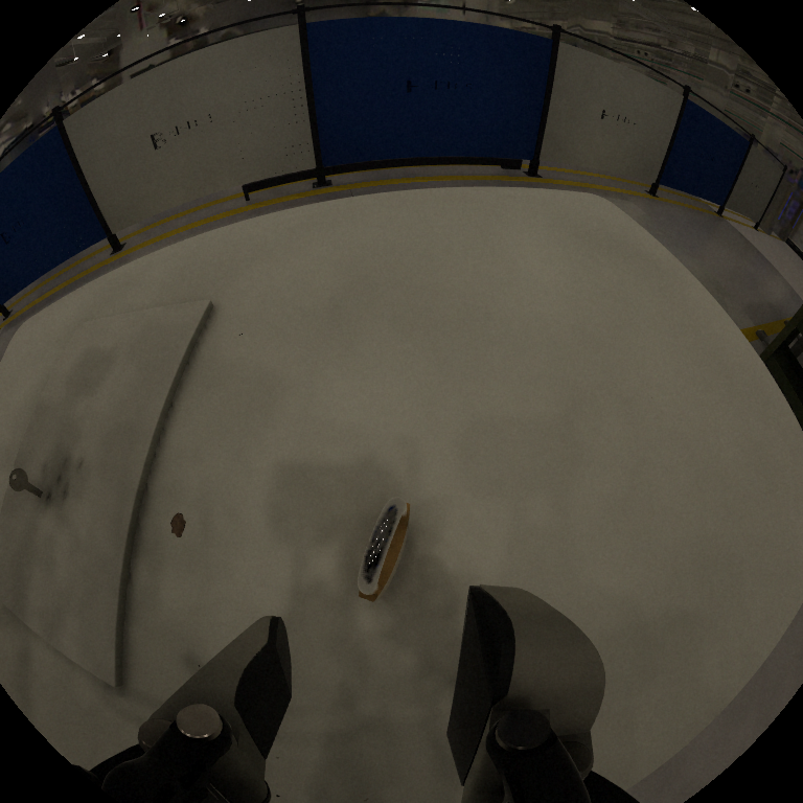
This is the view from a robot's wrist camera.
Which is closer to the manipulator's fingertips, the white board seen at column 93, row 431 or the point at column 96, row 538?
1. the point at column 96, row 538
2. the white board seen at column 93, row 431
1.
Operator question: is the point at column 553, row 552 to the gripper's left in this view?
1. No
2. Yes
1.
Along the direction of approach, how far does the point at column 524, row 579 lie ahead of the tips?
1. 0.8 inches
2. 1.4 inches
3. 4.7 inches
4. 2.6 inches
4.
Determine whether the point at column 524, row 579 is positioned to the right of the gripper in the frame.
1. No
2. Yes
2.
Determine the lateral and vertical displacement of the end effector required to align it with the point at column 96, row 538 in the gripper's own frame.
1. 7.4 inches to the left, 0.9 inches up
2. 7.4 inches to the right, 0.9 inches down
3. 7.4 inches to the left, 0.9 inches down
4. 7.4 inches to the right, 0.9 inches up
3.
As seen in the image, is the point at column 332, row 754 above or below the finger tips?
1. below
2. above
1.
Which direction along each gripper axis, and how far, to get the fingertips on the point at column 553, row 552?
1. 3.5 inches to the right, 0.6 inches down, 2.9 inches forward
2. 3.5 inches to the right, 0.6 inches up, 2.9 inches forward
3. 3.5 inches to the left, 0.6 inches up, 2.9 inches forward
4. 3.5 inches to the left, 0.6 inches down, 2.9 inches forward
1.
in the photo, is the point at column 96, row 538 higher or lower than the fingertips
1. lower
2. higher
2.
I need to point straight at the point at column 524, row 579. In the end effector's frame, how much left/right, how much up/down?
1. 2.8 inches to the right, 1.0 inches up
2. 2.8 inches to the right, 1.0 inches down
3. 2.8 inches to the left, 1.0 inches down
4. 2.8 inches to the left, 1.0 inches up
2.
